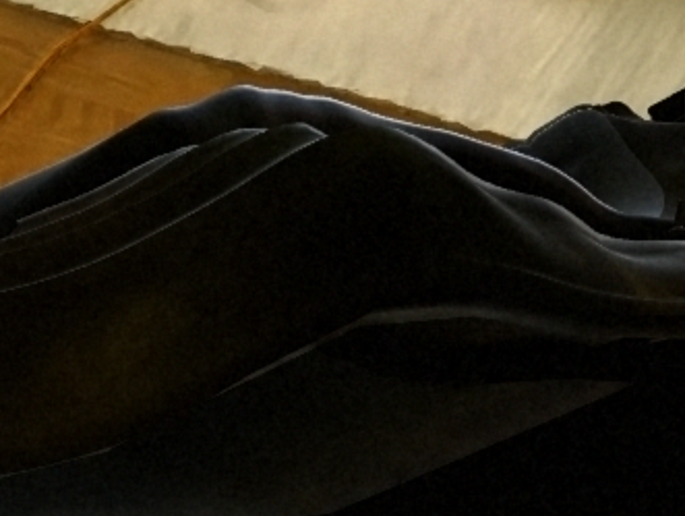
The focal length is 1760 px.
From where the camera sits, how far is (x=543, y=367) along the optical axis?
445 millimetres

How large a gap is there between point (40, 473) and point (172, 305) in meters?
0.081

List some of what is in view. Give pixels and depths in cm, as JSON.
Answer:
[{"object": "black backpack", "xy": [1, 388], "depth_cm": 19.5}]

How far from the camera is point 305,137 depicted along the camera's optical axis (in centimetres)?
22.1

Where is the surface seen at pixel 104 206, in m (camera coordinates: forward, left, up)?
(0.211, 0.028, 0.006)

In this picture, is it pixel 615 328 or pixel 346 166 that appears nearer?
pixel 346 166

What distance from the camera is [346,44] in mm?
2049

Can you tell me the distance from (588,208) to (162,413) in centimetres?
22.5

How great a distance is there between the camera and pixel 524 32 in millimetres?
1884

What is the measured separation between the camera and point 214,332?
0.656 ft

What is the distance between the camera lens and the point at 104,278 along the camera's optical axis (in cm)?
20.1

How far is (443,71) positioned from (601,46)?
0.195 meters

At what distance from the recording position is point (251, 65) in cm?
213.5

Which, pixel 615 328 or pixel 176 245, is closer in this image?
pixel 176 245

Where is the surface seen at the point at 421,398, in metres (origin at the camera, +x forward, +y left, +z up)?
(0.297, -0.013, -0.024)

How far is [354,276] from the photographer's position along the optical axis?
208 millimetres

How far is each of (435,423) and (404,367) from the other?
0.034m
